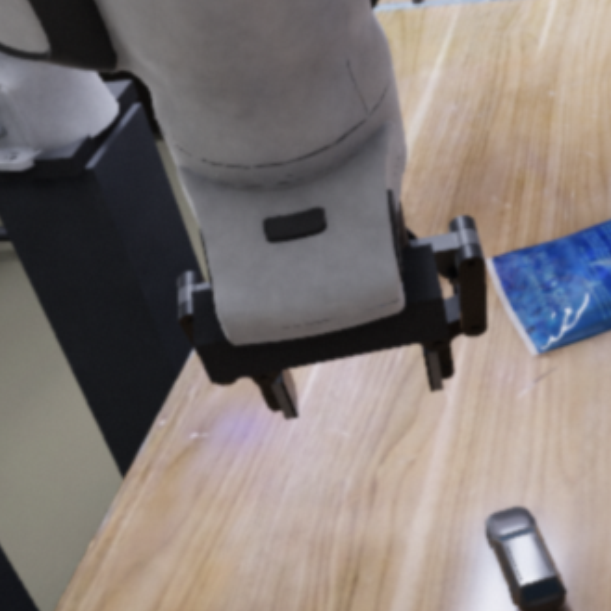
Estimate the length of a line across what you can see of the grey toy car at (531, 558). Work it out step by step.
Physical size: about 2.9 cm
Opposite edges: (501, 571), (549, 551)
Size in pixels = sqrt((549 - 501)^2 + (571 - 551)^2) = 52 px
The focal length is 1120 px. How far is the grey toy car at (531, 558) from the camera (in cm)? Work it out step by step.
Depth = focal length * physical size / size in pixels = 1120 * 2.9 / 52 = 62.5 cm
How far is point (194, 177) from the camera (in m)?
0.395
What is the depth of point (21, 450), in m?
2.219
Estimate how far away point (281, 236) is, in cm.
38.0
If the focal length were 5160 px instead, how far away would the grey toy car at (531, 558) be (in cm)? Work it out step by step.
Depth = focal length * physical size / size in pixels = 5160 * 2.9 / 52 = 287.8 cm
